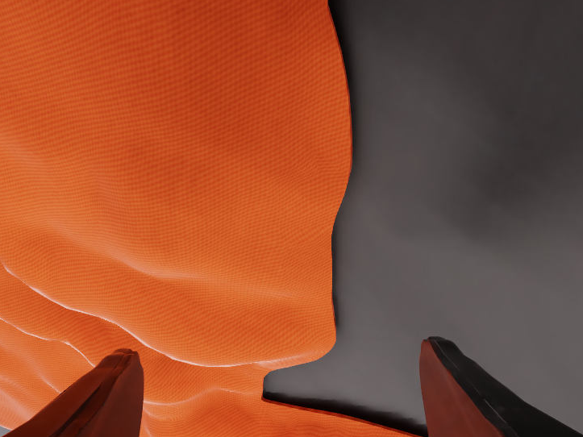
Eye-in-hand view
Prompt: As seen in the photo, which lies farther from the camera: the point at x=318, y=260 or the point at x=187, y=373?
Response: the point at x=187, y=373

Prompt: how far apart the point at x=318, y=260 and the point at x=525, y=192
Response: 0.059 m

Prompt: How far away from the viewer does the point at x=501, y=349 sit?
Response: 0.182 m

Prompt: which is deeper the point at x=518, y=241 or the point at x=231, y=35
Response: the point at x=518, y=241

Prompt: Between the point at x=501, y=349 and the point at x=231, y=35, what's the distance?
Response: 0.113 m

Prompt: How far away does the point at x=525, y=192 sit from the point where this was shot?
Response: 0.140 m

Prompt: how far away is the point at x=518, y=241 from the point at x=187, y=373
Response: 0.142 m

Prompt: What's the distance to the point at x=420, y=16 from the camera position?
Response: 0.121 m

